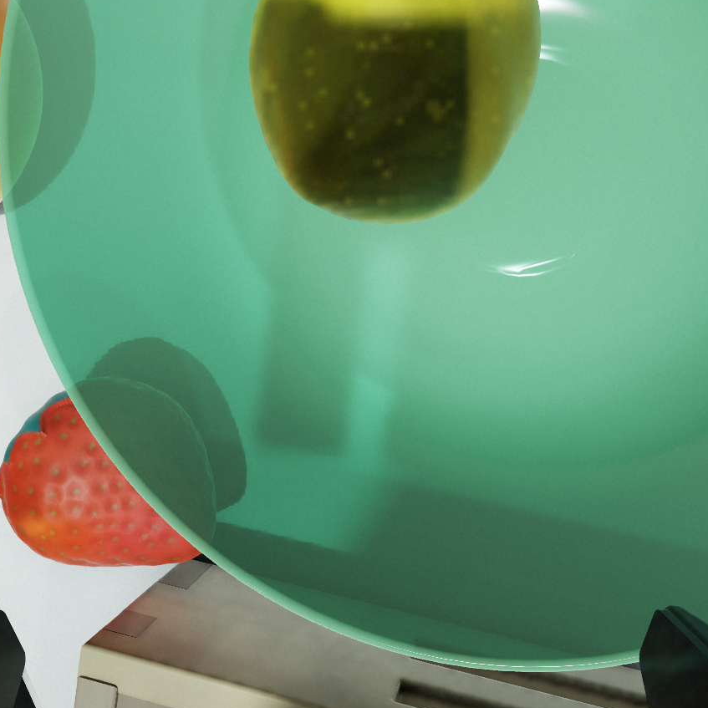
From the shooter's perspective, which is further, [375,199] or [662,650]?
[375,199]

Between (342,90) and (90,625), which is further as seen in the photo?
(90,625)

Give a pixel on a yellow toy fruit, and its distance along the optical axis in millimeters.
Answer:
(420, 110), 165 millimeters

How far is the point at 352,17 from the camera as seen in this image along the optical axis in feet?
0.53

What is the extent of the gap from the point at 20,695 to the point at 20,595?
0.97 m

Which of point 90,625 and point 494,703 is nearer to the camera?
point 494,703

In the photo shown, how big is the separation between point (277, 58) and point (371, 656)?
0.13m

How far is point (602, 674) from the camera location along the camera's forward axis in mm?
220

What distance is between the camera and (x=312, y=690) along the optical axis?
19.3 centimetres

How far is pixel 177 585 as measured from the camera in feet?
0.76

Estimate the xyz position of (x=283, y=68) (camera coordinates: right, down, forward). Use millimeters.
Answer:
(-12, -50, 171)

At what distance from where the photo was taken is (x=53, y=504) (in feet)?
0.67

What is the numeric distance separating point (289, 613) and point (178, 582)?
0.03 metres

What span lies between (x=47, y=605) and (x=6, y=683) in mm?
156

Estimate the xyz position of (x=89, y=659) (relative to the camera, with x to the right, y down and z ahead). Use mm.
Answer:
(-54, 62, 196)

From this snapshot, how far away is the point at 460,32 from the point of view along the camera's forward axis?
0.528ft

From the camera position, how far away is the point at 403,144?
16.9 cm

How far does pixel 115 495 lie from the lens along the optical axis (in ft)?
0.68
